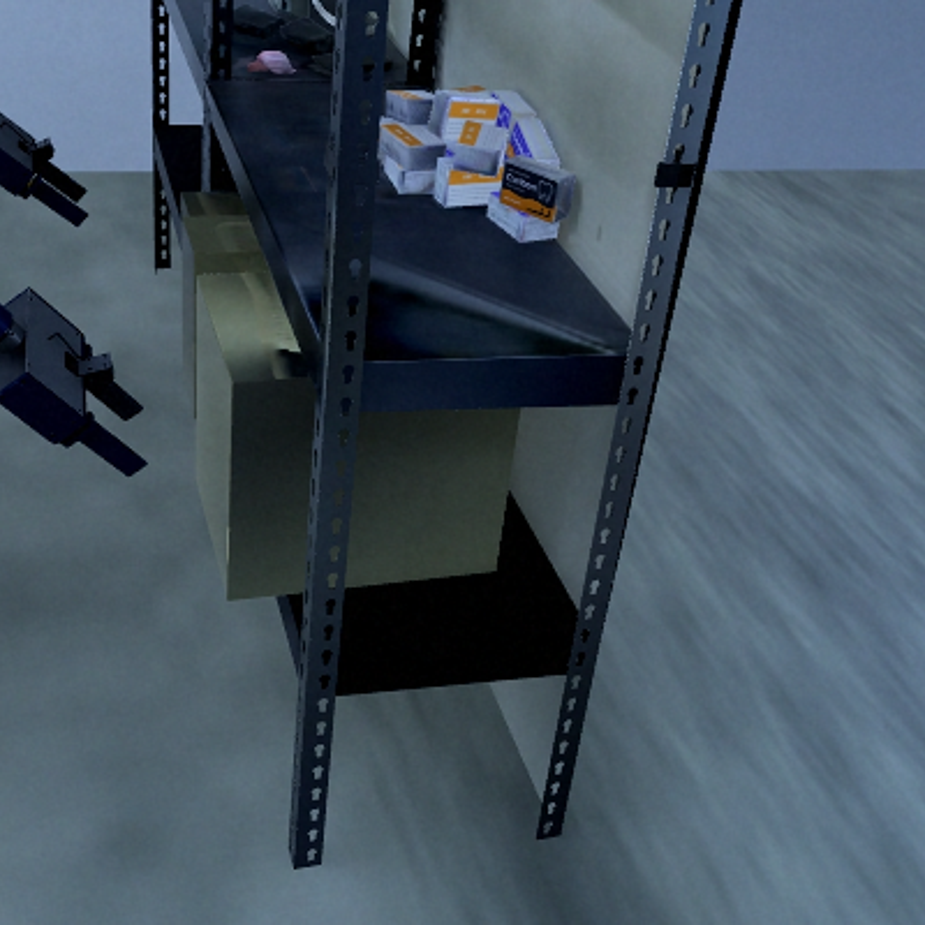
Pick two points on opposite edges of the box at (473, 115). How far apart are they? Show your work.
Real span: about 9.2 cm
Edge pixels: (430, 115), (497, 115)
Span in the image = 497 - 430 = 67 px
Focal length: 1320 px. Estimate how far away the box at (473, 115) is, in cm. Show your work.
Depth = focal length * real span / span in the image = 1320 * 9.2 / 67 = 181.3 cm
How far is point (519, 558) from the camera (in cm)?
176.0
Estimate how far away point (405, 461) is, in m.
1.58
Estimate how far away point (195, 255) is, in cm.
180.8
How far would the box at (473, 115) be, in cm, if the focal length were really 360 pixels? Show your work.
Depth = focal length * real span / span in the image = 360 * 9.2 / 67 = 49.4 cm
